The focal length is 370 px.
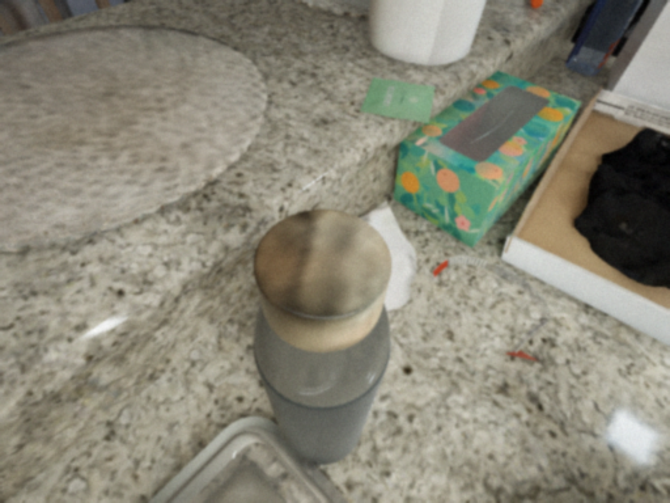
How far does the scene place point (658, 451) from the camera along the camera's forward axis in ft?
1.011

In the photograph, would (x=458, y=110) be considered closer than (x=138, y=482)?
No

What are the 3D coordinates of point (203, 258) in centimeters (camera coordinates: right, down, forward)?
(-10.0, 0.5, 27.8)

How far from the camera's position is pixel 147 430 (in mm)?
307

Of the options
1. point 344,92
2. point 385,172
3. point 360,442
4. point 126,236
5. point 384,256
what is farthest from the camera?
point 385,172

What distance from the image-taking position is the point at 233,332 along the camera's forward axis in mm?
363

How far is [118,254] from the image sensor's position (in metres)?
0.274

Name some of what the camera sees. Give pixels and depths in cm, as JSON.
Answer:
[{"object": "green floral tissue box", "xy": [488, 152], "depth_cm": 40.0}, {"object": "round woven placemat", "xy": [72, 151], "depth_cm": 33.8}, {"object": "green flat packet", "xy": [415, 98], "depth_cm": 41.0}]

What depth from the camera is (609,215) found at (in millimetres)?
435

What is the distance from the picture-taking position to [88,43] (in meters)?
0.467

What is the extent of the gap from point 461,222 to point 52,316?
15.17 inches

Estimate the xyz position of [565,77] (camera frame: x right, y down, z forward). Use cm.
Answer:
(43.8, -32.8, 69.5)

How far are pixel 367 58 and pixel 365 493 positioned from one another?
47.6 centimetres

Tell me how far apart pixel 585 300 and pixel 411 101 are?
11.16 inches

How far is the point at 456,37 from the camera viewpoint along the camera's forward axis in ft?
1.453

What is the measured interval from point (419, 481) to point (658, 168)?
48.0 centimetres

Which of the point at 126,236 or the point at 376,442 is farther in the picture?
the point at 376,442

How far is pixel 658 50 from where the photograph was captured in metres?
0.569
